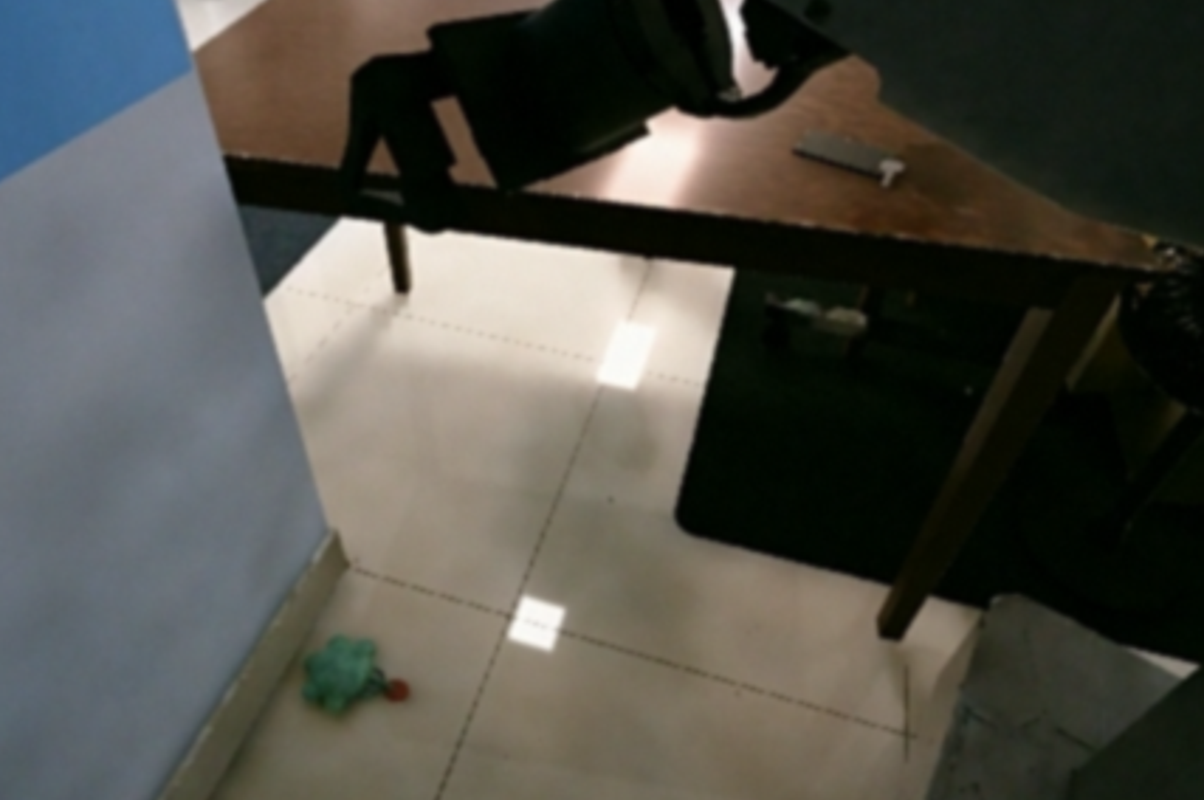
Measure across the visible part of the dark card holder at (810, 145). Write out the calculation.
Actual size ≈ 11.4 cm
Opposite edges: (804, 138), (899, 173)
Size in the image = √((899 - 804)² + (173 - 138)²) = 101 px
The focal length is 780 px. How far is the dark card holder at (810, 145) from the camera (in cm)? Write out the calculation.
Depth = focal length · actual size / size in the image = 780 · 11.4 / 101 = 88.0 cm
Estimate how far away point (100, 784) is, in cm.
82.0
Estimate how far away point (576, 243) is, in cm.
84.3
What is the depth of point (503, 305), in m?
1.804
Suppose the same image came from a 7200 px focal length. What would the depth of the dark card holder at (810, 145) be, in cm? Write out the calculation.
Depth = focal length · actual size / size in the image = 7200 · 11.4 / 101 = 812.7 cm
